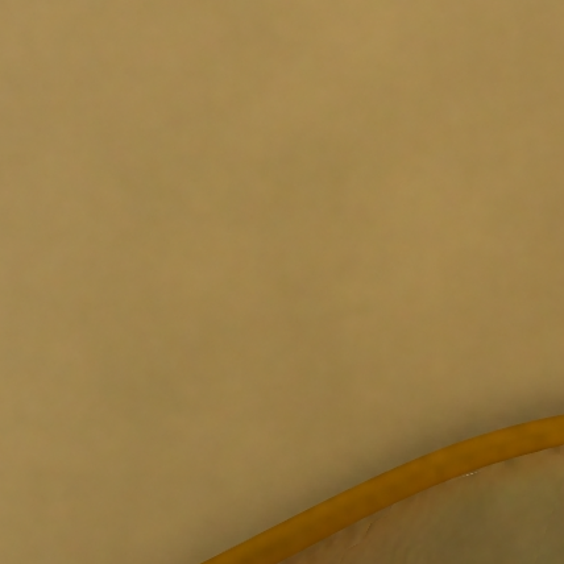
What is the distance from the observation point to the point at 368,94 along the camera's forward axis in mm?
121

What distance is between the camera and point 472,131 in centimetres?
12.1

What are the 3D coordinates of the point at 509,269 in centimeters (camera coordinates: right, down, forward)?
(2.7, -0.1, 12.1)

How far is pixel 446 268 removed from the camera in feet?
0.399

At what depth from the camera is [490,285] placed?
0.121 meters

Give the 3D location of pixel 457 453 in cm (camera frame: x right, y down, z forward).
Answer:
(1.6, 1.6, 9.6)

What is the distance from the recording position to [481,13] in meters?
0.120

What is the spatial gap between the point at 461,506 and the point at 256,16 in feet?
0.199

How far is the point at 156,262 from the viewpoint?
123 millimetres

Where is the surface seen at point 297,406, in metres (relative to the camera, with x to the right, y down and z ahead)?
(0.002, 0.015, 0.123)

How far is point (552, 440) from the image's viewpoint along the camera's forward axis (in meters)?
0.096

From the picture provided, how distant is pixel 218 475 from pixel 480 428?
32 mm

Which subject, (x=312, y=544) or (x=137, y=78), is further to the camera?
(x=137, y=78)

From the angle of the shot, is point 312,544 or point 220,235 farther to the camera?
point 220,235

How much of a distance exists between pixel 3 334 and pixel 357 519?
5.3 cm

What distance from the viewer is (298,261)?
12.2 cm

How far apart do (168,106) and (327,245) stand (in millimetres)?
25

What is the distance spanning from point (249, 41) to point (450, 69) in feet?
0.077

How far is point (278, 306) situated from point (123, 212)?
2.1cm

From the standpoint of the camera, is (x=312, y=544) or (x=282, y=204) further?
(x=282, y=204)

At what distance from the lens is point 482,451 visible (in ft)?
0.315
